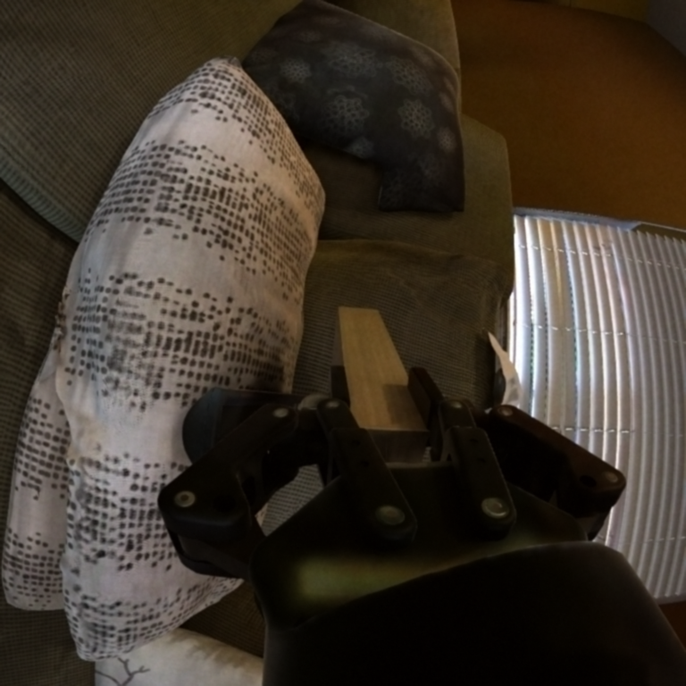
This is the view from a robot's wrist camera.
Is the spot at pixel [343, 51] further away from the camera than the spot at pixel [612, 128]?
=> nope
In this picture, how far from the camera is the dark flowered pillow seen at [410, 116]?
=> 502 millimetres
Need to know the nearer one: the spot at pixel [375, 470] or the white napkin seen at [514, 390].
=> the spot at pixel [375, 470]
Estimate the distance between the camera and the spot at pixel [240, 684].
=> 246 millimetres
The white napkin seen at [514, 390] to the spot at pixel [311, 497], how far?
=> 353 millimetres
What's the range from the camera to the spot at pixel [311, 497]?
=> 418 millimetres
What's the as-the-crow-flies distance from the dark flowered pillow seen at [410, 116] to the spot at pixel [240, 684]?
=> 835 millimetres
